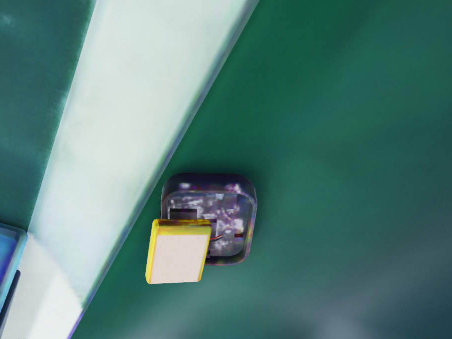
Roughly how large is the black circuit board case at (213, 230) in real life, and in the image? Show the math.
True size ≈ 4.7 cm
Edge pixels: (152, 223), (252, 236)
Size in the image = sqrt((252 - 152)^2 + (236 - 223)^2) = 101 px
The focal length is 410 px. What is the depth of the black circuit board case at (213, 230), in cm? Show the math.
Distance = focal length * true size / size in the image = 410 * 4.7 / 101 = 19.1 cm
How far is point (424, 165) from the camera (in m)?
0.18
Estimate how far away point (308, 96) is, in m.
0.15
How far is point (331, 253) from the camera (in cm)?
21.8
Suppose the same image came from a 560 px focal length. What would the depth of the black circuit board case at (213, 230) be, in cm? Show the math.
Distance = focal length * true size / size in the image = 560 * 4.7 / 101 = 26.1 cm
